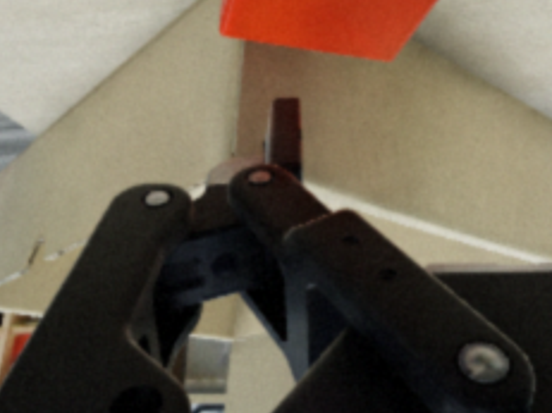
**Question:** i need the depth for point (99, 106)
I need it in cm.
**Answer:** 29.7

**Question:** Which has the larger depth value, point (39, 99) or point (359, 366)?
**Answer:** point (39, 99)

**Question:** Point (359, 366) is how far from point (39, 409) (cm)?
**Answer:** 3.8

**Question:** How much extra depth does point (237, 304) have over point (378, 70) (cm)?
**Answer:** 31.1

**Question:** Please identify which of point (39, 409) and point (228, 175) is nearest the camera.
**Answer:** point (39, 409)

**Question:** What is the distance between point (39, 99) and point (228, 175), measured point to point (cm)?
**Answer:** 23.0

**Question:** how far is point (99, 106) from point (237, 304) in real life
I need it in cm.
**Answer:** 28.6

